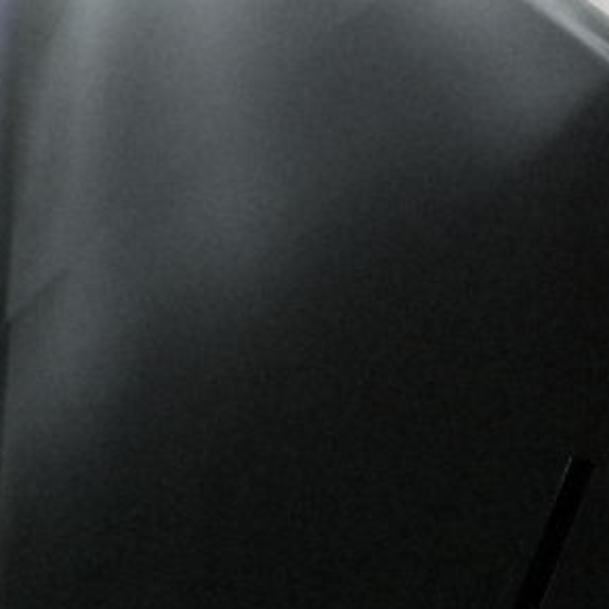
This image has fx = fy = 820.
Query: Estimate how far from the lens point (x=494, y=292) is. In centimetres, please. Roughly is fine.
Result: about 5 centimetres
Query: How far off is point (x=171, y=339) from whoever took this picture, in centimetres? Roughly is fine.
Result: about 4 centimetres
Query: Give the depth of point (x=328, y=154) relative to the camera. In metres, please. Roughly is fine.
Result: about 0.05 metres
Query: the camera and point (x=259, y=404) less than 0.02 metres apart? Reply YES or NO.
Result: NO
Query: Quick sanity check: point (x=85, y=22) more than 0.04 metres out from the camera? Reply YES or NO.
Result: YES
